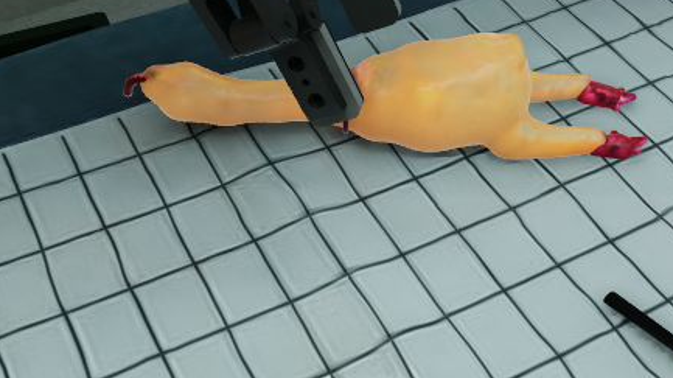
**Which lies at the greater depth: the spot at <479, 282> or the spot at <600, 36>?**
The spot at <600, 36>

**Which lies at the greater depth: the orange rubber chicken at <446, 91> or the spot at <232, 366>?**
The orange rubber chicken at <446, 91>

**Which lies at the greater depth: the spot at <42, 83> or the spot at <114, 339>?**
The spot at <42, 83>

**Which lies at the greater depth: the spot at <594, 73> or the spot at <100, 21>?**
The spot at <100, 21>

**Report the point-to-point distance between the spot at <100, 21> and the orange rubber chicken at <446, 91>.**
114.2cm

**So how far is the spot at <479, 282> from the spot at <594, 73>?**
20.2cm

